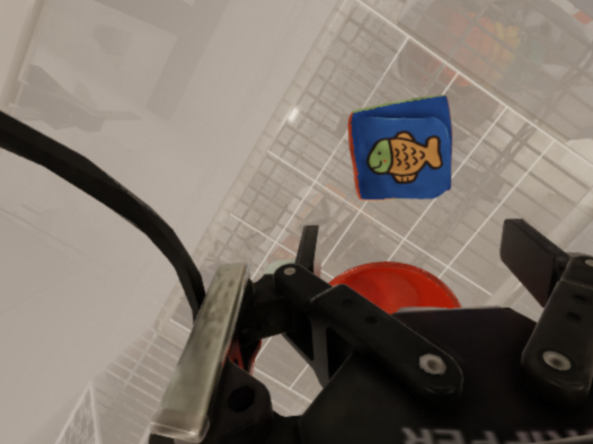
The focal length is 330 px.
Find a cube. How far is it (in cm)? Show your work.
Pixel: (397, 158)
Edge pixels: (350, 155), (452, 145)
Size in pixels = sqrt((452 - 350)**2 + (155 - 145)**2) = 102 px
Actual size ~ 7.7 cm
Depth = focal length * actual size / size in pixels = 330 * 7.7 / 102 = 24.9 cm
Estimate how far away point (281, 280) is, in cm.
10.9
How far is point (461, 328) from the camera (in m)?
0.087
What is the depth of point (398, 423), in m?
0.064
